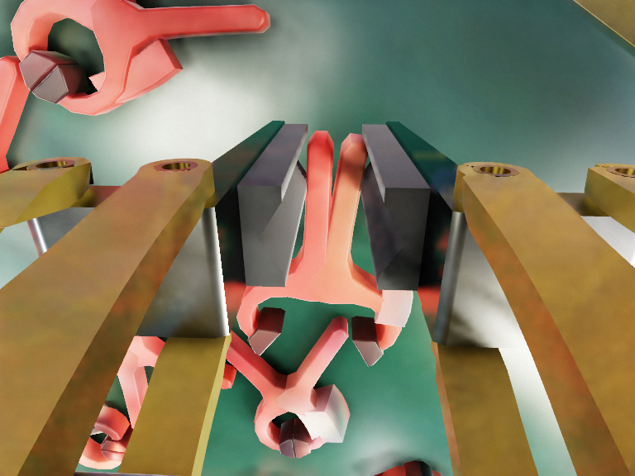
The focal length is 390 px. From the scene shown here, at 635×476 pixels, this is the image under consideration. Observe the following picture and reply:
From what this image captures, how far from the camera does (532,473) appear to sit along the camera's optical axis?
0.04 meters

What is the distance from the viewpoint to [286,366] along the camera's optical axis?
21.9 centimetres

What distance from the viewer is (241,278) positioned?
72mm

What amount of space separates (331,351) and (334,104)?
11.7 cm

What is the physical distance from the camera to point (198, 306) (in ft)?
0.20

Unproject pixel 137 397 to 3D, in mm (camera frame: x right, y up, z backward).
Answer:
(-98, -87, -214)

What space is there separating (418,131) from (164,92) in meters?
0.11

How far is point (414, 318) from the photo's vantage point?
20.2 centimetres

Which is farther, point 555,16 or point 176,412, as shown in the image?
point 555,16

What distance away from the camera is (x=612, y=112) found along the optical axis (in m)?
0.16

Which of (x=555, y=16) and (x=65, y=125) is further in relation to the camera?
(x=65, y=125)

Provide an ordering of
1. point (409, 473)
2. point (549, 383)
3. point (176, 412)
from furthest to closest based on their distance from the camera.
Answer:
point (409, 473) > point (176, 412) > point (549, 383)

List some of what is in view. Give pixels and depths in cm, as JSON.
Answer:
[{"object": "red clamp", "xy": [140, 59], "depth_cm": 14.5}]

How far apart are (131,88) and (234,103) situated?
0.04 metres

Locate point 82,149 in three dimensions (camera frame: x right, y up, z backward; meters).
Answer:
(-0.103, 0.039, -0.172)

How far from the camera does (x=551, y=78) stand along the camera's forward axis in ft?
0.50

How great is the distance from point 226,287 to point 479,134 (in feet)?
0.46

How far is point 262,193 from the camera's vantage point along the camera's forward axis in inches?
2.65
